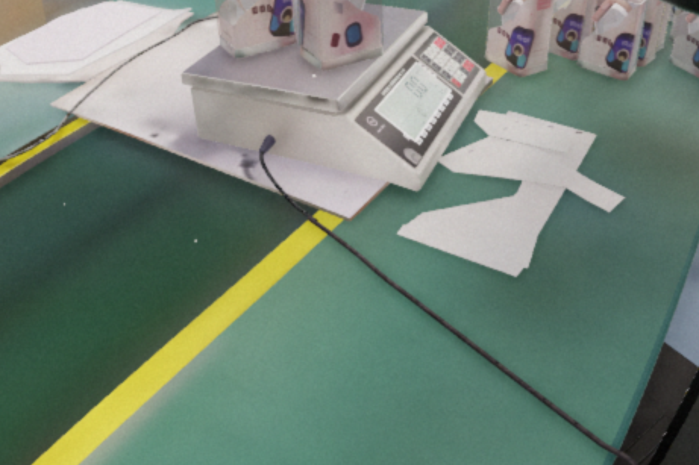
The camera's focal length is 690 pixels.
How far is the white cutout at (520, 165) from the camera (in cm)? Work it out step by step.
Real size: about 19.8 cm
Edges: (456, 149), (610, 189)
Size in pixels = sqrt((610 - 456)^2 + (189 - 149)^2) = 159 px
Depth = focal length * real size / size in pixels = 690 * 19.8 / 159 = 85.9 cm
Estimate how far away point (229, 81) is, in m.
0.80
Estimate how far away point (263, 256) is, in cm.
73.0
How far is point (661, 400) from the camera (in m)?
1.11
